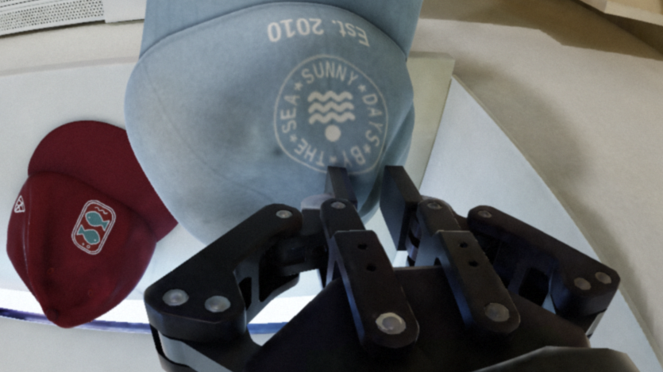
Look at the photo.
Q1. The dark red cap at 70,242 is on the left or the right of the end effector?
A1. left

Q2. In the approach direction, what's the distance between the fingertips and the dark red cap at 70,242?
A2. 14 cm

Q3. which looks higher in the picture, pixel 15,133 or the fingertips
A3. pixel 15,133

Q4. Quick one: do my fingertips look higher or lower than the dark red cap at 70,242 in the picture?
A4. higher

